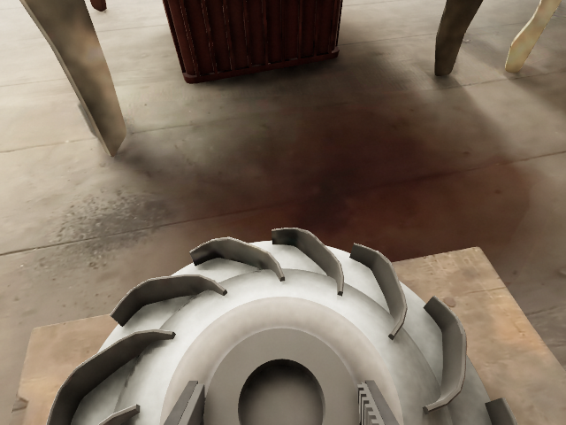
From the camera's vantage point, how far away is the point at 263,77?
1.897 ft

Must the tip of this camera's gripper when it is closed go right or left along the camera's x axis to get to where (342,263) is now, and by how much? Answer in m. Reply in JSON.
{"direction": "right", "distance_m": 0.039}

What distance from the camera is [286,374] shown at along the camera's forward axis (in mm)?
140

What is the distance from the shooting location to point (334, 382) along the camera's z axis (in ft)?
0.43

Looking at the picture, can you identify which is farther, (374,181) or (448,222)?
(374,181)

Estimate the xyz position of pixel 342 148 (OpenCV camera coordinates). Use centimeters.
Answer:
(8.6, -9.2, 46.0)

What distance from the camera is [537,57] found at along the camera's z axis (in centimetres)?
61.7

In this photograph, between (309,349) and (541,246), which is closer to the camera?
(309,349)

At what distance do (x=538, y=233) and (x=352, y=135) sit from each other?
25.9 centimetres

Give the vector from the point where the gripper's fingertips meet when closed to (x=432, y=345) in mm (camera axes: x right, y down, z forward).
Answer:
(82, -1, 46)

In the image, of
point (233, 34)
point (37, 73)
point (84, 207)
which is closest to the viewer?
point (84, 207)

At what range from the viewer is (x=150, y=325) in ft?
0.59

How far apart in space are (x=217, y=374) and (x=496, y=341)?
0.628ft

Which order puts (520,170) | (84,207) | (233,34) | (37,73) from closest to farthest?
(84,207)
(520,170)
(233,34)
(37,73)

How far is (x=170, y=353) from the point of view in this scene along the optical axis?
14.6 centimetres

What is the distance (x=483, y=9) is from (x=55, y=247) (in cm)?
98.0

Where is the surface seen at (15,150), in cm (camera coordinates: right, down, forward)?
(-38.5, -9.0, 46.2)

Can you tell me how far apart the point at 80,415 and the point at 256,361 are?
0.10 meters

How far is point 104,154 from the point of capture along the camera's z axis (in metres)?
0.46

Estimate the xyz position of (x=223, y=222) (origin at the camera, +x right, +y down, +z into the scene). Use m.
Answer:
(-0.071, 0.012, 0.380)

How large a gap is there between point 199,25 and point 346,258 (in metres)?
0.47

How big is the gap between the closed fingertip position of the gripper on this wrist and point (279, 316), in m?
0.04

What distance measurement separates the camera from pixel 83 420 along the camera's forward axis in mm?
153

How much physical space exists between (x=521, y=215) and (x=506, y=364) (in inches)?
9.65

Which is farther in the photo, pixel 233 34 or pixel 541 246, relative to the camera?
pixel 233 34

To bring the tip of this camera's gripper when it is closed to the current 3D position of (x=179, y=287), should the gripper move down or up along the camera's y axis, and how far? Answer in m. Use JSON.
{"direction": "up", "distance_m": 0.031}

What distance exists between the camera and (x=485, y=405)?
0.522ft
